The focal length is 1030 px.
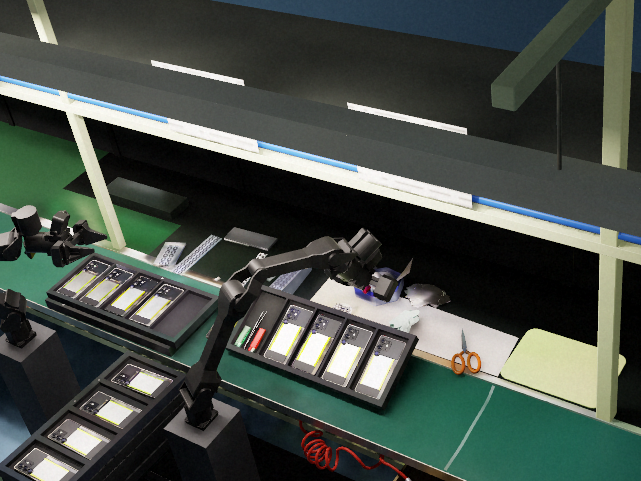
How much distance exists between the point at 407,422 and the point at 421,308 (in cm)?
41.0

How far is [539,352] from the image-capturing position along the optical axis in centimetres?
265.8

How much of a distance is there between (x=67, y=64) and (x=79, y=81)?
69mm

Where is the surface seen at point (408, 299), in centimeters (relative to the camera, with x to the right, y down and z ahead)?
(24.9, 16.7, 290.0)

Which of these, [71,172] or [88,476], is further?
[71,172]

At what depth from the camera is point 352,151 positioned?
6.503 ft

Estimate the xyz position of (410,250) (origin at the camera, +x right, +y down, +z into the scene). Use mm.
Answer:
(270, 30, 3069)

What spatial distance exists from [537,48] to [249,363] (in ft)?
4.836

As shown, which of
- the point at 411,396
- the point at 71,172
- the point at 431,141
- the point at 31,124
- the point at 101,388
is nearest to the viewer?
the point at 431,141

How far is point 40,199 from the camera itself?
11.794ft

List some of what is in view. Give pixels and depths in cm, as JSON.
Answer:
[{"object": "phone", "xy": [105, 409], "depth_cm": 275.8}, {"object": "light green mat", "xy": [546, 367], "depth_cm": 261.3}, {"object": "black tray", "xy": [183, 306], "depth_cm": 296.4}]

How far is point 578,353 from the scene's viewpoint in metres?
2.634

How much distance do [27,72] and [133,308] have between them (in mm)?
801

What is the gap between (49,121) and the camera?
12.732 ft

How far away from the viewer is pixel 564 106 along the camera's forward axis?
243.2 cm

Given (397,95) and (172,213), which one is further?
(172,213)

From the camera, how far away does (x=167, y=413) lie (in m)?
2.789

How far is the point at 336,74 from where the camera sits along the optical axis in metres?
2.717
